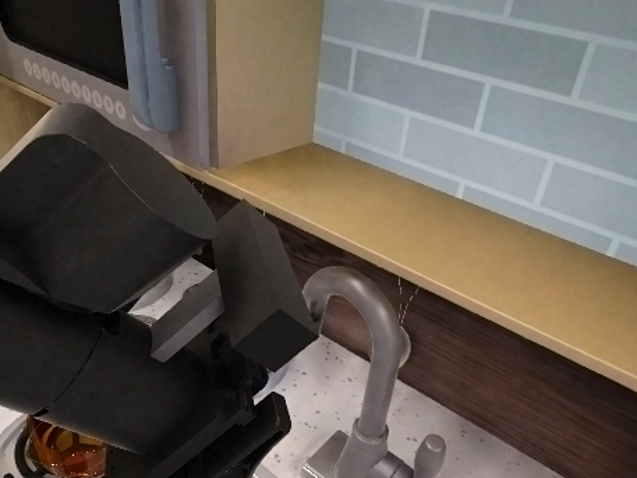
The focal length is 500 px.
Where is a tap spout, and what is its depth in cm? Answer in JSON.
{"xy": [381, 363], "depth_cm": 35.0}
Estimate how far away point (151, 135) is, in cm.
38.7
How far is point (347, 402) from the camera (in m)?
0.517
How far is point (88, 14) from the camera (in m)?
0.389
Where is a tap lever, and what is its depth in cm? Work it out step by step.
Location: (436, 457)
Endpoints: (414, 460), (443, 467)
Span in the image = sqrt((443 - 414)**2 + (467 - 460)**2) = 30 px
Physical span ~ 2.1 cm
Depth = focal length * physical span / span in the image = 500 * 2.1 / 30 = 35.0 cm
